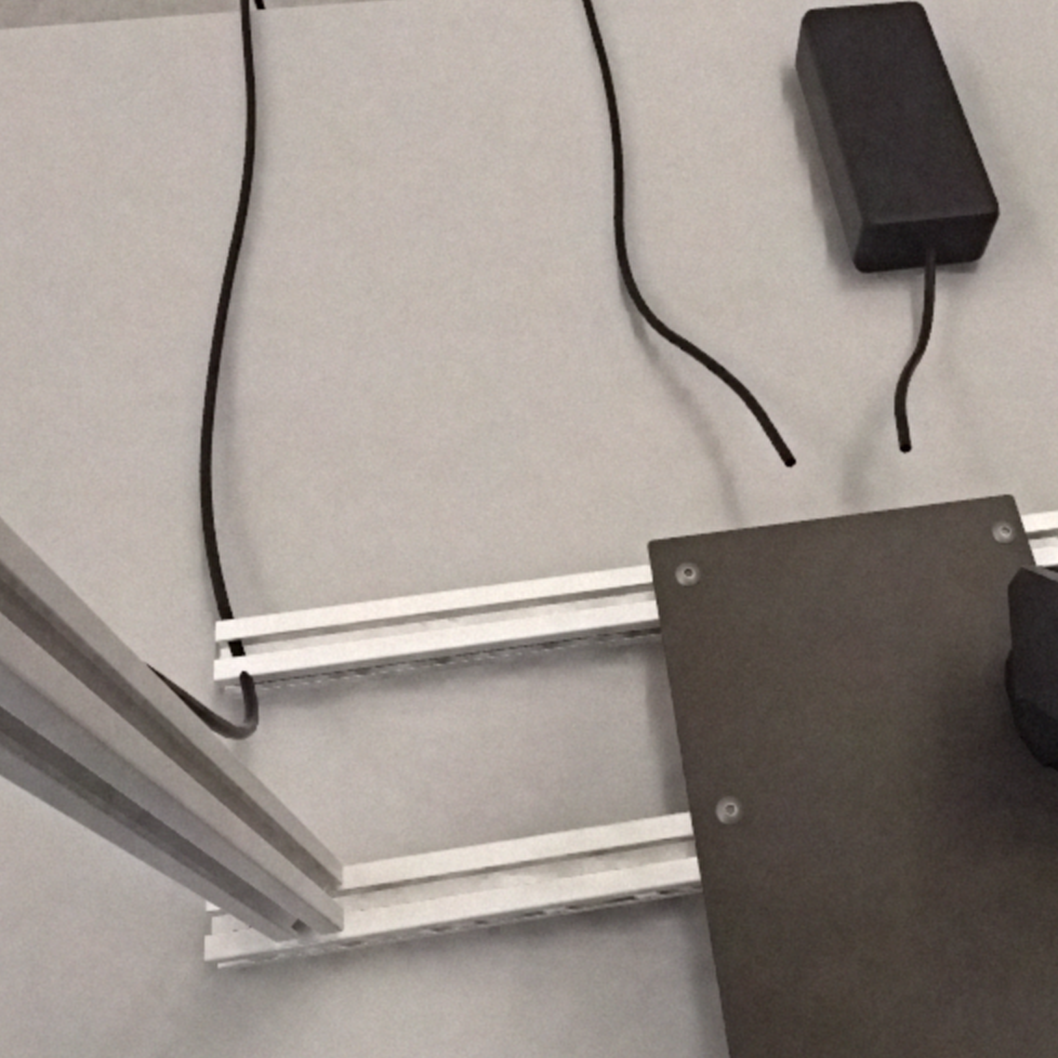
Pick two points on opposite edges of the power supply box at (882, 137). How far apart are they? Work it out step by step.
Actual size ≈ 6.2 cm
Edges: (821, 156), (964, 114)
Size in pixels = √((964 − 821)² + (156 − 114)²) = 149 px
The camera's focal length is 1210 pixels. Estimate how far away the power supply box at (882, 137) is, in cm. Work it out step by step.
Distance from the camera = focal length × actual size / size in pixels = 1210 × 6.2 / 149 = 50.3 cm
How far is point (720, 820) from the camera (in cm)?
36.8
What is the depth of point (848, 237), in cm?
50.6
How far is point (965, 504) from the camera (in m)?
0.43
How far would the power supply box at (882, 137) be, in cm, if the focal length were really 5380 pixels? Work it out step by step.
Distance from the camera = focal length × actual size / size in pixels = 5380 × 6.2 / 149 = 223.9 cm
